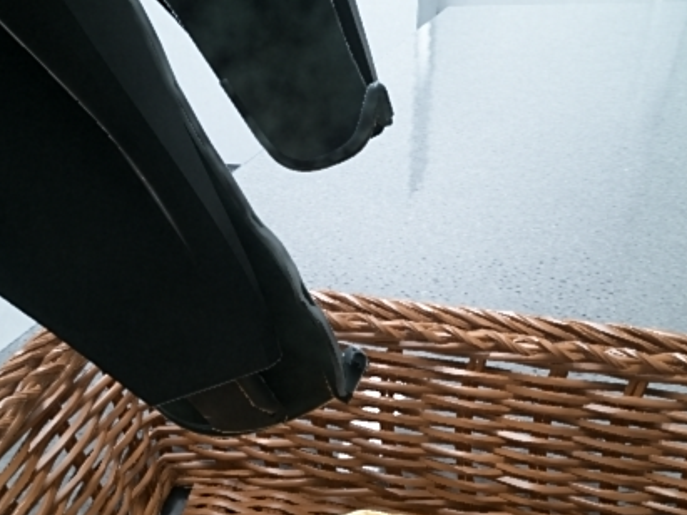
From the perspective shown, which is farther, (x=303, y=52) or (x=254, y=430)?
(x=303, y=52)

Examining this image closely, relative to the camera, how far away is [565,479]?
19.7 cm

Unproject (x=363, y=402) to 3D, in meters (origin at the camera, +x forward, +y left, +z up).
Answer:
(0.210, -0.006, -0.047)

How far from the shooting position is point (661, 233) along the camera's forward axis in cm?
40.8

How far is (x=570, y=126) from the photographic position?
23.55 inches

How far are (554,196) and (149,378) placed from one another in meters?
0.42

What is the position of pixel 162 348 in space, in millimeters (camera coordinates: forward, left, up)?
(71, 20, -10)

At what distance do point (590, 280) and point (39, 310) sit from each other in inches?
13.04

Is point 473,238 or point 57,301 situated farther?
point 473,238

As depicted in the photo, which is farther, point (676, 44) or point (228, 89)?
point (676, 44)

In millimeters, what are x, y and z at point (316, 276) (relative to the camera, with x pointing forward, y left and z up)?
(365, 15, -11)

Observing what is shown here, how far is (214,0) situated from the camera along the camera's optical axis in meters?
0.13

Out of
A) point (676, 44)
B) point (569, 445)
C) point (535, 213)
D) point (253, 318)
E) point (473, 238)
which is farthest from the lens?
point (676, 44)

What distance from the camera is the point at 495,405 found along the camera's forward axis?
202 mm

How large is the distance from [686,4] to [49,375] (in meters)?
1.24

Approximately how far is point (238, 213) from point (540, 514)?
17.1 cm

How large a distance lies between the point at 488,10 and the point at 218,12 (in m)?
1.17

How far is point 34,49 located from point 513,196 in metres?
0.43

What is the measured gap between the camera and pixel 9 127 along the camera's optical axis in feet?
0.20

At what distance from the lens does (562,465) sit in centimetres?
19.8

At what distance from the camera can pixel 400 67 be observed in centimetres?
83.0

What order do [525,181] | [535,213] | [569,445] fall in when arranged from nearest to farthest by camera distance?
[569,445] → [535,213] → [525,181]

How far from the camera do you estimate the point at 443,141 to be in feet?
1.88
